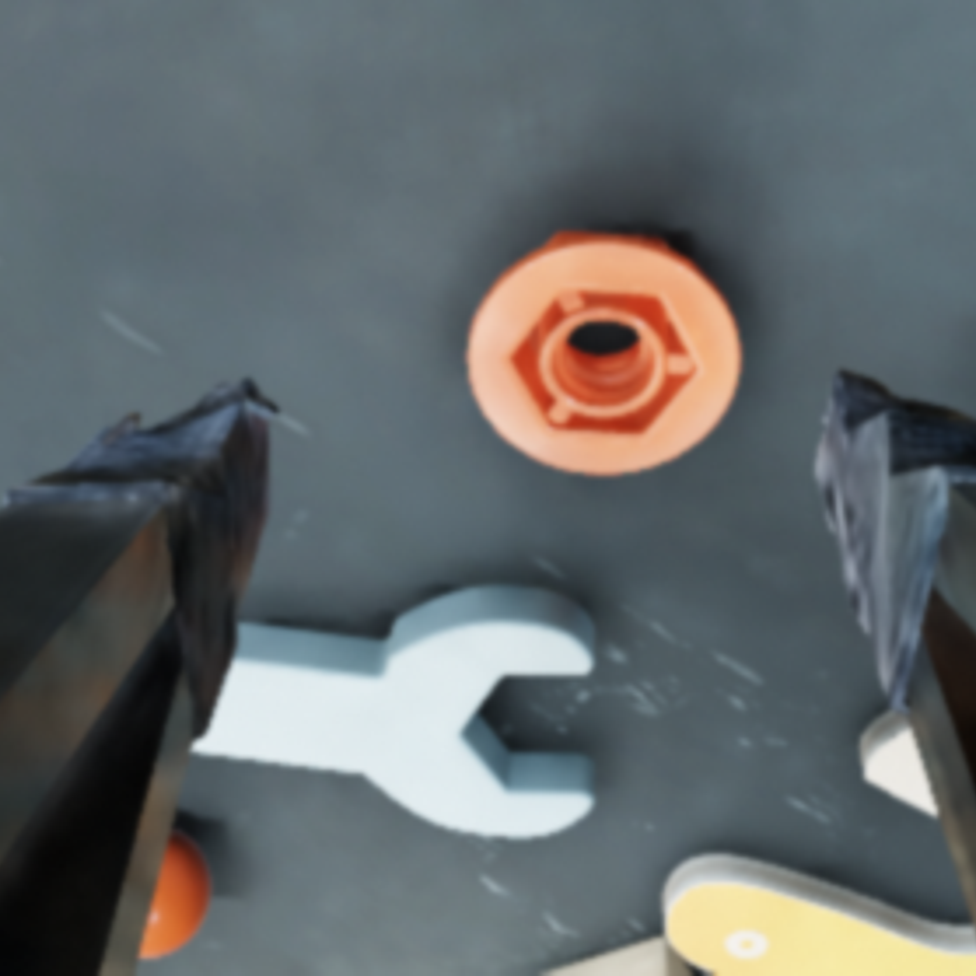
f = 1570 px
The distance between the camera and the red nut comes out to 19 centimeters.
The red nut is roughly 3 centimeters across.
